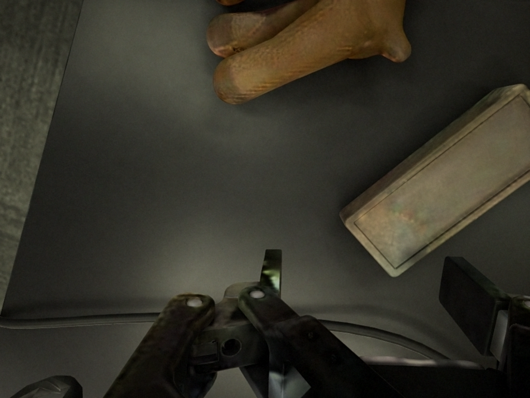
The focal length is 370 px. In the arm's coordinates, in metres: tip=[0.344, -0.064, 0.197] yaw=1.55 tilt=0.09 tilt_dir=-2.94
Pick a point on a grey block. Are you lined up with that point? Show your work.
Grey block: at (442, 174)
Going straight down, the gripper lands at: (332, 217)
Offset right in the picture ~ 0.060 m
Offset up in the picture ~ 0.035 m
Picture right, in the arm's axes = (cos(yaw), sin(yaw)) = (cos(1.55), sin(1.55)) = (0.021, 1.000)
Picture up, in the arm's axes = (-sin(yaw), cos(yaw)) = (-1.000, 0.021)
Move = offset right * picture right + offset up * picture up = 0.060 * (0.021, 1.000) + 0.035 * (-1.000, 0.021) = (-0.034, 0.061) m
Goal = tip + move = (0.344, -0.064) + (-0.034, 0.061) = (0.310, -0.003) m
Distance to move = sqrt((-0.034)**2 + 0.061**2) = 0.070 m
Lined up (within 0.02 m)? 0.070 >= 0.02, so no
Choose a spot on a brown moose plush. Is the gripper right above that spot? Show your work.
Brown moose plush: at (246, 72)
Going straight down, the gripper lands at: (332, 217)
Offset right in the picture ~ -0.058 m
Offset up in the picture ~ 0.092 m
Picture right, in the arm's axes = (cos(yaw), sin(yaw)) = (cos(1.55), sin(1.55)) = (0.021, 1.000)
Picture up, in the arm's axes = (-sin(yaw), cos(yaw)) = (-1.000, 0.021)
Move = offset right * picture right + offset up * picture up = -0.058 * (0.021, 1.000) + 0.092 * (-1.000, 0.021) = (-0.093, -0.056) m
Goal = tip + move = (0.344, -0.064) + (-0.093, -0.056) = (0.251, -0.120) m
Distance to move = sqrt((-0.093)**2 + (-0.056)**2) = 0.109 m
Lined up (within 0.02 m)? 0.109 >= 0.02, so no
